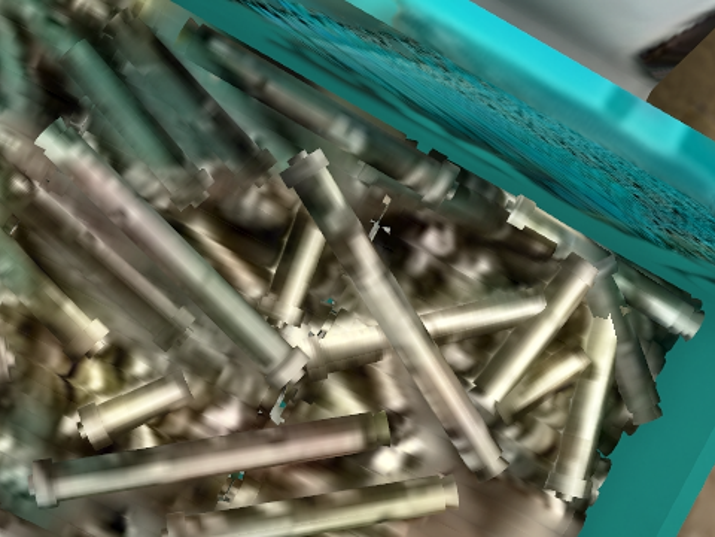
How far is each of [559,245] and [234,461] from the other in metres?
0.088

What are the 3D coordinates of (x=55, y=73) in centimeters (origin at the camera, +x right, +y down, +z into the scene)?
(-6.7, -4.3, 37.8)

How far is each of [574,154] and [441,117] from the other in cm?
3.8

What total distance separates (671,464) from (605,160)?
9.4cm

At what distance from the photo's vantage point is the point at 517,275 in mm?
386

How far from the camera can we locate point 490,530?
1.264ft

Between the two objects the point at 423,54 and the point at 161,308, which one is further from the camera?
the point at 161,308

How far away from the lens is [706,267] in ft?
1.172

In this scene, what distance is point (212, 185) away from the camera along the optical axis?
380mm

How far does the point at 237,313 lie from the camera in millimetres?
371

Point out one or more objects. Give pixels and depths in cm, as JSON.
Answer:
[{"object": "anchor bolt", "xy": [97, 170], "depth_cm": 37.0}]

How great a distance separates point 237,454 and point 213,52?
8.8 centimetres

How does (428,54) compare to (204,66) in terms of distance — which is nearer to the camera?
(428,54)

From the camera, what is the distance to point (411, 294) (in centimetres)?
38.4

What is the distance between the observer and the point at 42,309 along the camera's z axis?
372mm

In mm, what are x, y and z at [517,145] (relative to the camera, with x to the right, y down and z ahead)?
(32, -25, 341)

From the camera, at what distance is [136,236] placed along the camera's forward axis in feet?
1.216

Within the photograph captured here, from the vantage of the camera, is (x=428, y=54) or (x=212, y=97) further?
(x=212, y=97)
